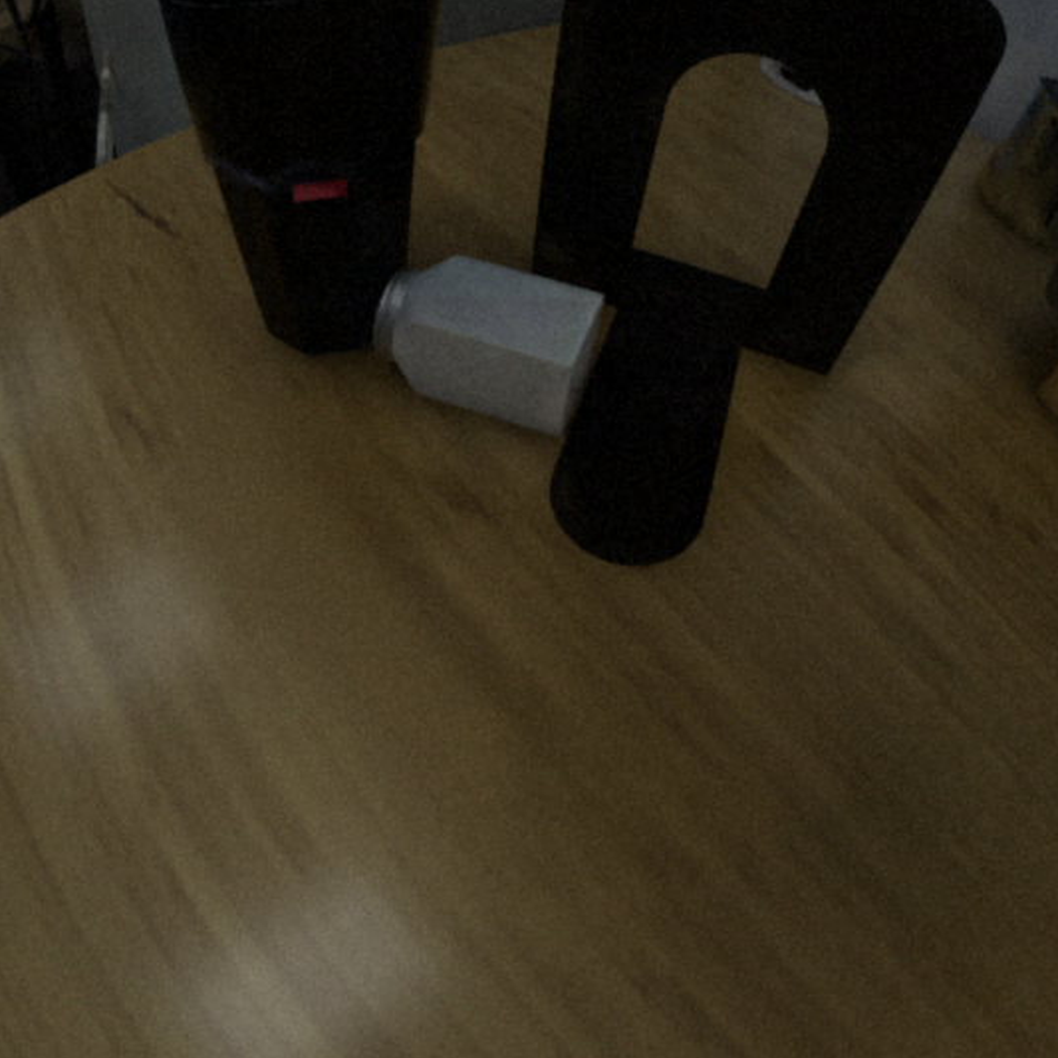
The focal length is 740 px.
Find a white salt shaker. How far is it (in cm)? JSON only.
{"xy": [515, 368], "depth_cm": 21.1}
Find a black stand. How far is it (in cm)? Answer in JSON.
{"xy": [882, 34], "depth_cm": 15.4}
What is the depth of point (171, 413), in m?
0.217
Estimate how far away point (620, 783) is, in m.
0.181
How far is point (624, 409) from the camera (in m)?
0.242
